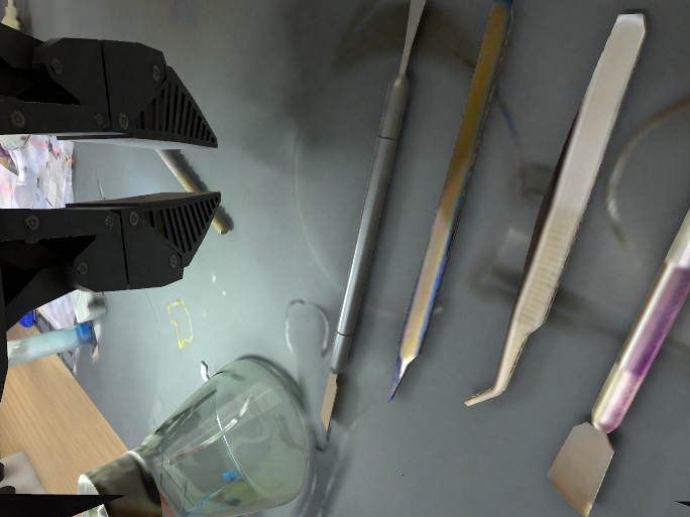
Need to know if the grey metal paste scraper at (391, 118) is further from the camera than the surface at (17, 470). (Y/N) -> N
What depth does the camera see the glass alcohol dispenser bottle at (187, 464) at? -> 20.1 centimeters
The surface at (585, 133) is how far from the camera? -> 12.6 centimeters
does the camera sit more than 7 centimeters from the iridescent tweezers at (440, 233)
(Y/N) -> Y
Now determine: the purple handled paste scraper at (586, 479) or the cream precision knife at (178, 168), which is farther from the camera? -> The cream precision knife
